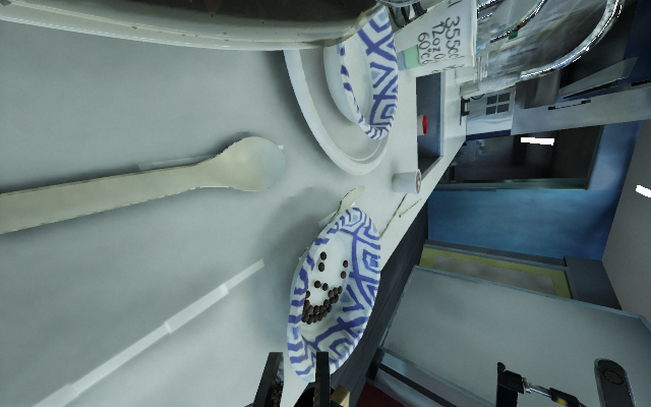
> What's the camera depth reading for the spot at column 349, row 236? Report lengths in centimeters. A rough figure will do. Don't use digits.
twenty-three centimetres
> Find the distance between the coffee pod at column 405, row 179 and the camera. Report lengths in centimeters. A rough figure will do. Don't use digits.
thirty-five centimetres
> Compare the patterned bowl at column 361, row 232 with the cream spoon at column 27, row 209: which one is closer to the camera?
the cream spoon
